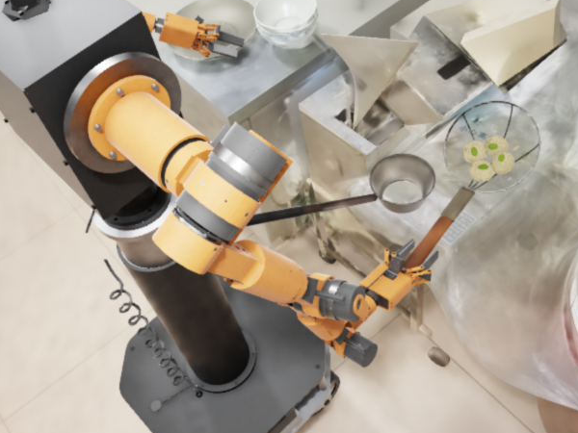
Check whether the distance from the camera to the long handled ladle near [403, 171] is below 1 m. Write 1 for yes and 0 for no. 0
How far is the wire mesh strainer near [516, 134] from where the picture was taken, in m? 1.67 m
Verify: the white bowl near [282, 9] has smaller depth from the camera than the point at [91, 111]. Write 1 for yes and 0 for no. 0
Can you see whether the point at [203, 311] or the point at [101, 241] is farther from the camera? the point at [101, 241]
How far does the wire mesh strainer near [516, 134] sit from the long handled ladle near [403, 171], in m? 0.29 m
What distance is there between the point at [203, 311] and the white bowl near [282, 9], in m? 0.90 m
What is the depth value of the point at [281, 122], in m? 1.94 m
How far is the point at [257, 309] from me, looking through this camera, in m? 1.88 m
